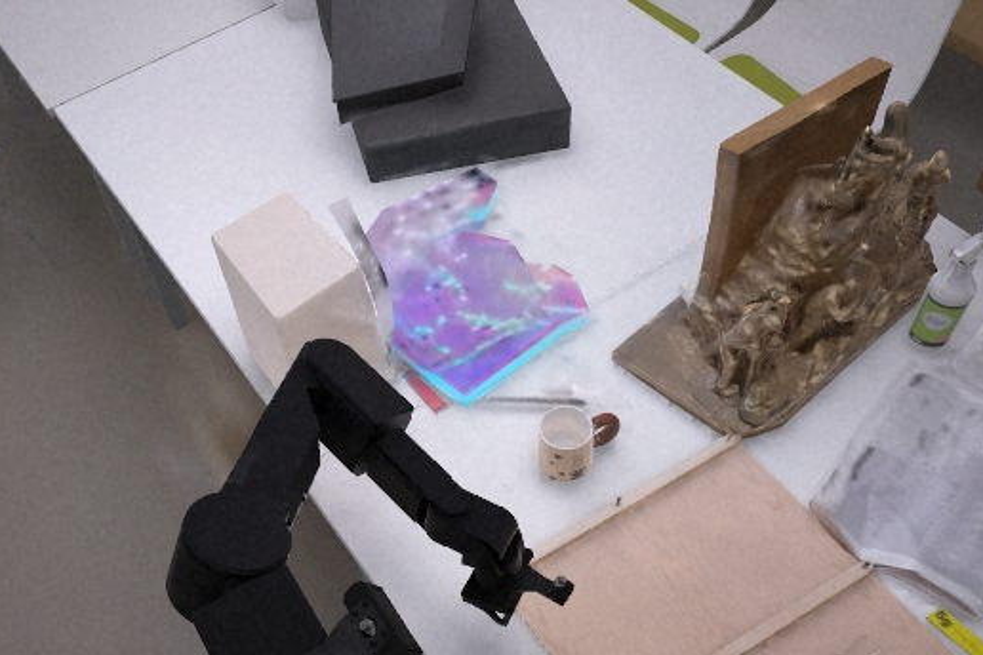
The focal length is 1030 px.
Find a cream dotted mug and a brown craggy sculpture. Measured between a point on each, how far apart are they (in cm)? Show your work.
Cream dotted mug: at (572, 435), depth ~ 166.7 cm
Brown craggy sculpture: at (789, 301), depth ~ 157.4 cm
Gap in the image plane ~ 37.3 cm
Depth gap = 166.7 - 157.4 = 9.3 cm
Total distance = sqrt(gap in the image plane**2 + depth gap**2) = sqrt(37.3**2 + 9.3**2) = 38.4 cm
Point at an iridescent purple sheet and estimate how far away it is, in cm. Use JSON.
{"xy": [460, 330], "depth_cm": 179.5}
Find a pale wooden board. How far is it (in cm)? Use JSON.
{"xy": [724, 575], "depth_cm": 151.2}
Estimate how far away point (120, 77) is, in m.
2.385
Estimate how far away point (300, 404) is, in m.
1.324
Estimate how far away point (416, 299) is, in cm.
184.6
